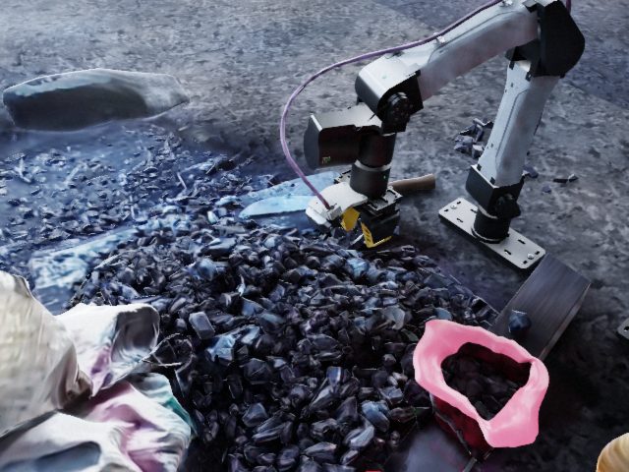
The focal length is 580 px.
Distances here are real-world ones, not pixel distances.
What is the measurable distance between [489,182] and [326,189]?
29.0 cm

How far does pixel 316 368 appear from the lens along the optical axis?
0.815m

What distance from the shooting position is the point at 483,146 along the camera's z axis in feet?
4.195

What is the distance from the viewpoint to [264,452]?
2.419 feet

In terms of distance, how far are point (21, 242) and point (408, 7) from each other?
1.380 meters

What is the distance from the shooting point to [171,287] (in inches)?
33.90

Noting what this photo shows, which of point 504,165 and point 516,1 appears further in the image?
point 504,165

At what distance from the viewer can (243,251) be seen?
92.1cm

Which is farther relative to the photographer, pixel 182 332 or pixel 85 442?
pixel 182 332

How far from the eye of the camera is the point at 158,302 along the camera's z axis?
84.4 centimetres

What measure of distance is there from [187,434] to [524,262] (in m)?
0.634

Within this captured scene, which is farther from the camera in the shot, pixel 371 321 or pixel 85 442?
pixel 371 321

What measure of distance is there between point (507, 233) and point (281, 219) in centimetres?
42.1

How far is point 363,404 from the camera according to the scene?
0.769 m

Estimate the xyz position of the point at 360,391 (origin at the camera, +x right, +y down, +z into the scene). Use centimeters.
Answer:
(6.2, 21.2, 78.3)

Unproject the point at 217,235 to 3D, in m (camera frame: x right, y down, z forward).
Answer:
(-0.173, -0.001, 1.029)

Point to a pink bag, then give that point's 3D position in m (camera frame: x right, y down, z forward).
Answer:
(479, 434), at (0.193, 0.232, 0.675)

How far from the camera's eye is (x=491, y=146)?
92.3cm
